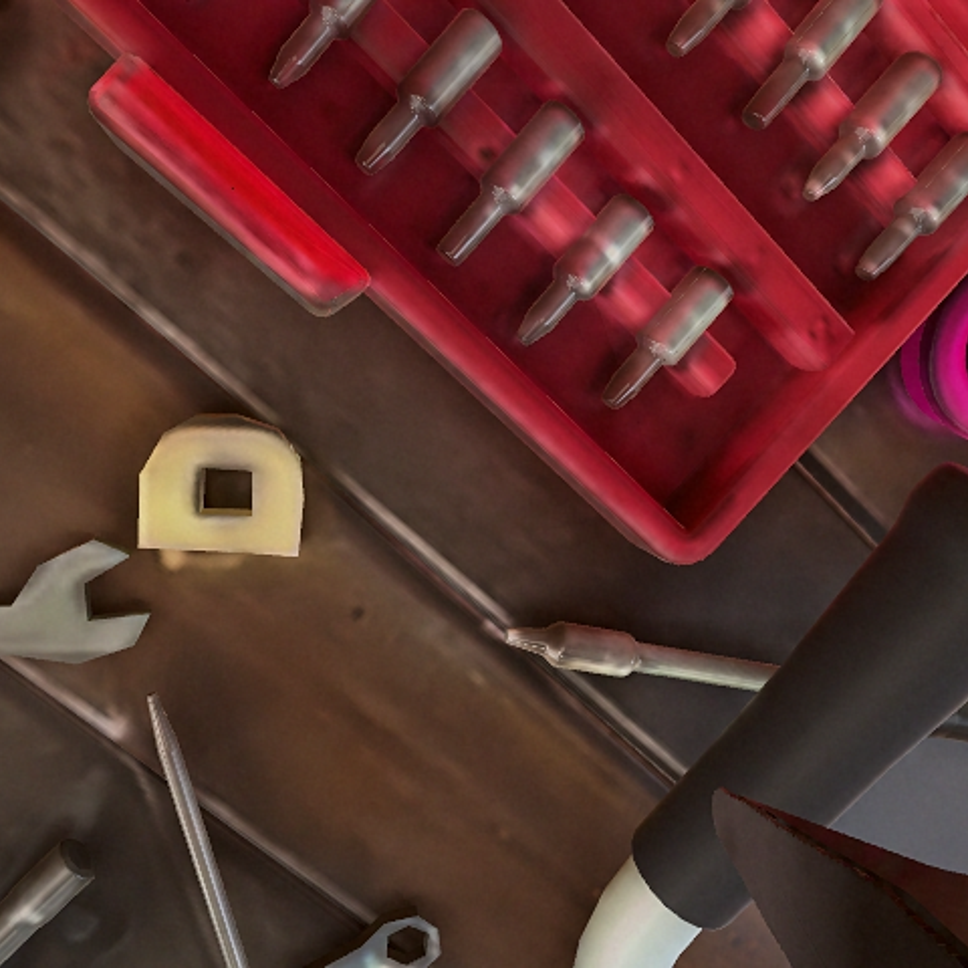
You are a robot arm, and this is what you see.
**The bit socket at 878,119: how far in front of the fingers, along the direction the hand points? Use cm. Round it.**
Around 7 cm.

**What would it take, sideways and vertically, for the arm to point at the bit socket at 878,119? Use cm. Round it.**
10 cm to the right, 11 cm up.

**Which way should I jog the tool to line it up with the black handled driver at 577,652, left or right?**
Right.

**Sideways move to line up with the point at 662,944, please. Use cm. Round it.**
6 cm to the right.

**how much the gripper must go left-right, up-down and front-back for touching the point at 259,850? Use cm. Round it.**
3 cm to the left, 6 cm down, 9 cm forward.

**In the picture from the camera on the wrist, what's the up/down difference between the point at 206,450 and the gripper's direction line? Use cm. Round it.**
4 cm up.

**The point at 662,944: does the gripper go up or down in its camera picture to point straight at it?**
Down.

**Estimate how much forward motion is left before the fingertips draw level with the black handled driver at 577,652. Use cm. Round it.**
Around 8 cm.

